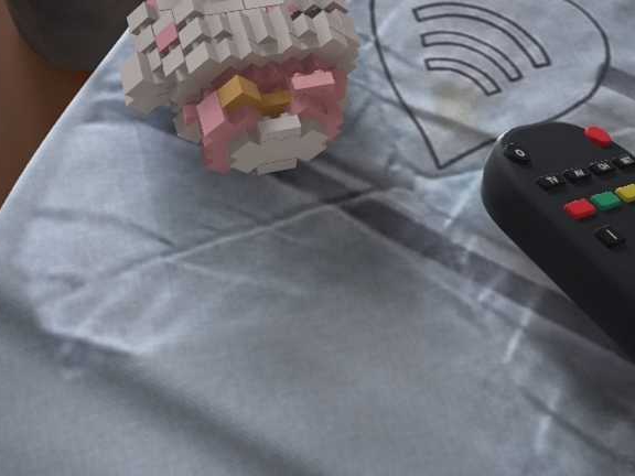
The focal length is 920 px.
Out of the point at (329, 130) and the black remote control located at (596, 231), closest to the camera is the black remote control located at (596, 231).
Along the camera's viewing axis, the point at (255, 18) is 20.6 cm out.
A string stretched from the point at (562, 123) to the black remote control located at (596, 231) would measure 4.1 cm.
The camera sees the point at (501, 168) at a depth of 19.1 cm.
From the viewpoint of this photo, the point at (338, 89) is 20.9 cm away.
The z-distance from the camera to the point at (534, 222) is 18.5 cm.
From the viewpoint of this photo, the point at (562, 123) is 21.3 cm away.
